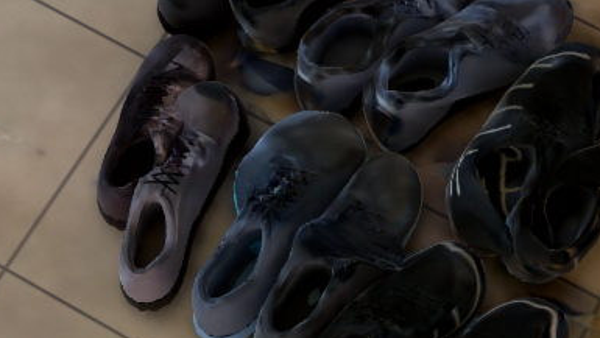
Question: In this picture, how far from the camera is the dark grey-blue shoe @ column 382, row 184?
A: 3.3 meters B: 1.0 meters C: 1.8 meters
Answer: C

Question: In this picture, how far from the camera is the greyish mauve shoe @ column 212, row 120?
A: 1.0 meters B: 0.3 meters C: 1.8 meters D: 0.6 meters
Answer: C

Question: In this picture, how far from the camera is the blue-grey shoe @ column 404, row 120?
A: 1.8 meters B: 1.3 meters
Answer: A

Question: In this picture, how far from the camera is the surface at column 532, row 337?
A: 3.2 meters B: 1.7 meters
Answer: B

